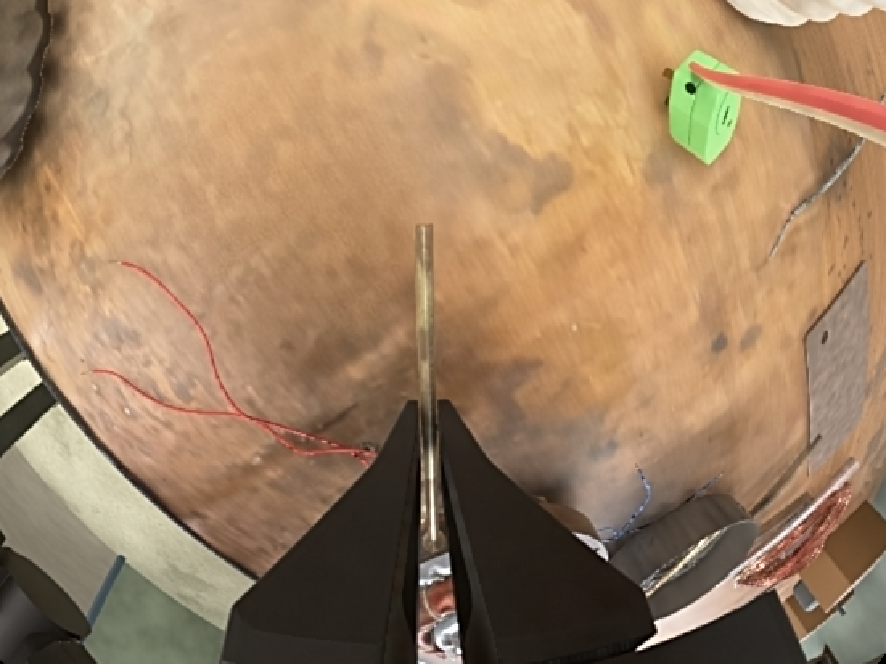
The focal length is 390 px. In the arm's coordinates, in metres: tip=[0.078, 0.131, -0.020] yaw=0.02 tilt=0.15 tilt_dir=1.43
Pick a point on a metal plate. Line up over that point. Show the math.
Metal plate: at (843, 320)
Where the gripper would land: (421, 320)
Error right in the image ≈ 0.328 m
Error up in the image ≈ -0.022 m
Image right, in the arm's axes = (cos(yaw), sin(yaw)) = (cos(0.02), sin(0.02)) = (1.000, 0.020)
Image up, in the arm's axes = (-sin(yaw), cos(yaw)) = (-0.020, 1.000)
Move = error right × image right + error up × image up = 0.328 × (1.000, 0.020) + (-0.022) × (-0.020, 1.000) = (0.328, -0.015) m
Target = tip + move = (0.078, 0.131) + (0.328, -0.015) = (0.406, 0.116) m
Length of the move = √(0.328² + (-0.015)²) = 0.328 m
Lined up to begin with (within 0.02 m)? 0.328 ≥ 0.02, so no
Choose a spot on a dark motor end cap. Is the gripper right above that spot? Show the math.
Dark motor end cap: at (16, 151)
Where the gripper would land: (421, 320)
Error right in the image ≈ -0.212 m
Error up in the image ≈ 0.104 m
Image right, in the arm's axes = (cos(yaw), sin(yaw)) = (cos(0.02), sin(0.02)) = (1.000, 0.020)
Image up, in the arm's axes = (-sin(yaw), cos(yaw)) = (-0.020, 1.000)
Move = error right × image right + error up × image up = -0.212 × (1.000, 0.020) + 0.104 × (-0.020, 1.000) = (-0.214, 0.100) m
Target = tip + move = (0.078, 0.131) + (-0.214, 0.100) = (-0.136, 0.231) m
Length of the move = √((-0.214)² + 0.100²) = 0.236 m
Lined up (within 0.02 m)? 0.236 ≥ 0.02, so no
